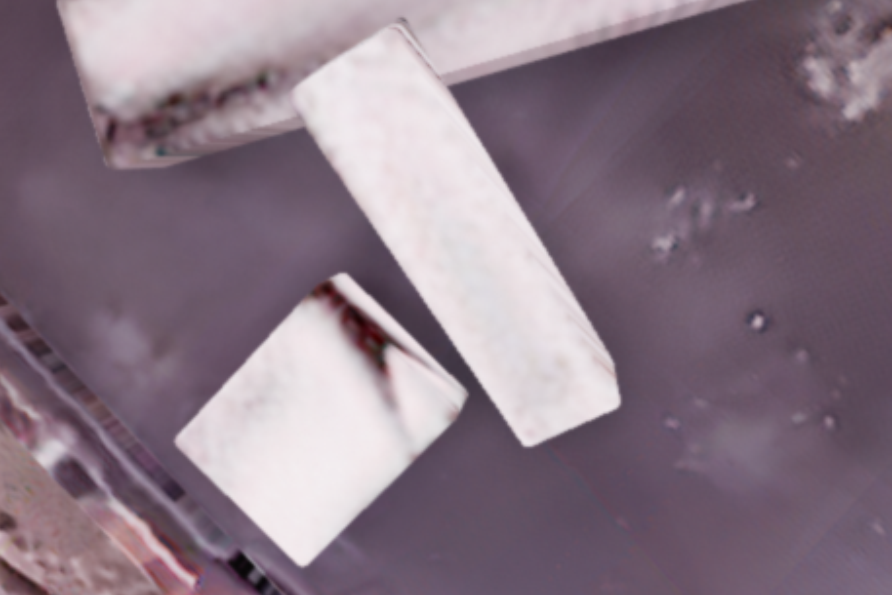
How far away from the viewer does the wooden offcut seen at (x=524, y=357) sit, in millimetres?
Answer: 219 millimetres.
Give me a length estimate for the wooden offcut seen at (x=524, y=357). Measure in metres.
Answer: 0.114 metres.
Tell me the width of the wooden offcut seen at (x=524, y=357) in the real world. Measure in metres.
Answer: 0.035 metres.
